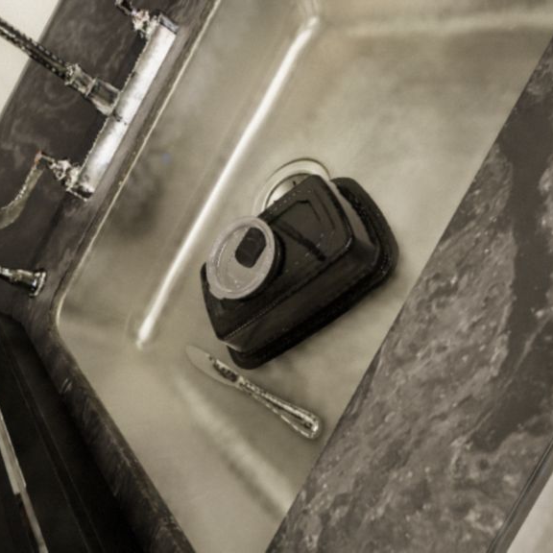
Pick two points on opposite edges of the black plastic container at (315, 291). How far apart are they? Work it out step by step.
True size ~ 21.2 cm
Opposite edges: (213, 329), (377, 206)
Apparent size = sqrt((377 - 213)**2 + (329 - 206)**2) = 205 px
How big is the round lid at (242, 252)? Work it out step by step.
True size ~ 8.8 cm
Opposite edges: (242, 216), (242, 298)
Apparent size = 298 - 216 = 82 px
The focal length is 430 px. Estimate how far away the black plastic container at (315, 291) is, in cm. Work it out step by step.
Distance = focal length * true size / apparent size = 430 * 21.2 / 205 = 44.5 cm
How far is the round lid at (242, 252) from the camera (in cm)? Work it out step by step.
Distance = focal length * true size / apparent size = 430 * 8.8 / 82 = 46.1 cm
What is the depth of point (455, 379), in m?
0.203
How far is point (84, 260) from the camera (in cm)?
52.5
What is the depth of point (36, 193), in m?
0.567
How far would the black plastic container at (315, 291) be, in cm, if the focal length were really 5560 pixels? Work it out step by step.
Distance = focal length * true size / apparent size = 5560 * 21.2 / 205 = 575.0 cm
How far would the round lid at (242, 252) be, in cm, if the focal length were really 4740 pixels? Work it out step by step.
Distance = focal length * true size / apparent size = 4740 * 8.8 / 82 = 508.7 cm
